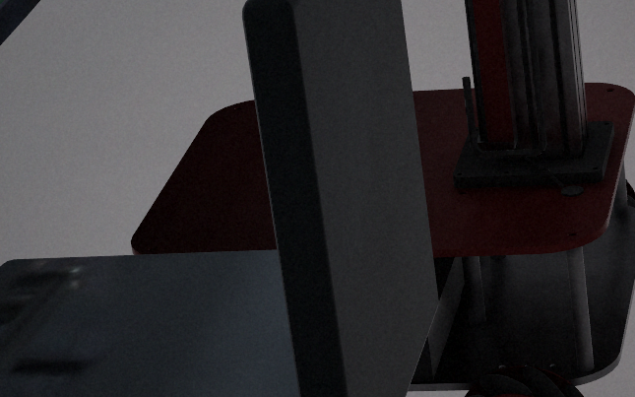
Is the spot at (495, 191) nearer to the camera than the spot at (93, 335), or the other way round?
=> The spot at (93, 335)
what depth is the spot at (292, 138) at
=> 2.13 m
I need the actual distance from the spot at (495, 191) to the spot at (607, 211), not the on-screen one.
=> 0.17 m
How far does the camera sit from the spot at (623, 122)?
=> 3.34 m
